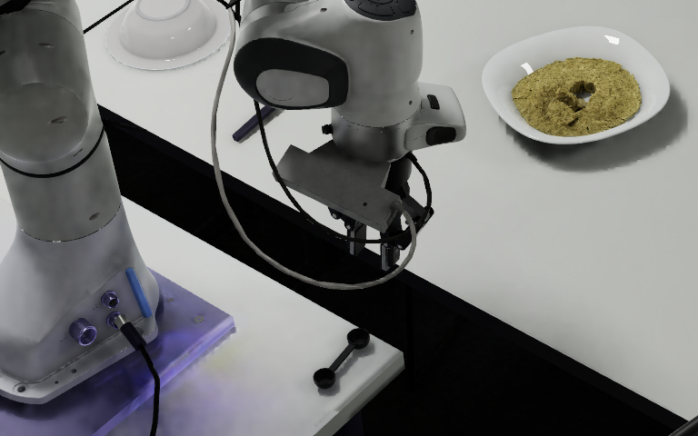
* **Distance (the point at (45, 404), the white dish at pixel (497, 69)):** 0.70 m.
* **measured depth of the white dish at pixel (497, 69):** 2.33 m.
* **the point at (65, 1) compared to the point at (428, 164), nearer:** The point at (65, 1).
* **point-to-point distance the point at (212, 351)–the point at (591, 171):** 0.50 m.
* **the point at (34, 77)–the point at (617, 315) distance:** 0.69 m.
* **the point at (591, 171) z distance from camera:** 2.23 m.
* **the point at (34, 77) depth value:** 1.75 m.
